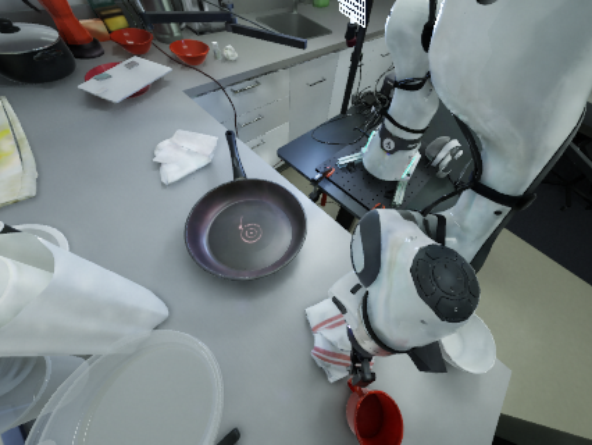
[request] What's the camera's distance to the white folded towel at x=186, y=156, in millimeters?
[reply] 702
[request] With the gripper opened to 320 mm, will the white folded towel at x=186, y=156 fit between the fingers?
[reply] Yep
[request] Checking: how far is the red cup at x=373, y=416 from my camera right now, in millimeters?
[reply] 441
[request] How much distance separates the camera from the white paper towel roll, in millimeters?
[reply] 228
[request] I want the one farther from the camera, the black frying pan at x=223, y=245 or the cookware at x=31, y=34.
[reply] cookware
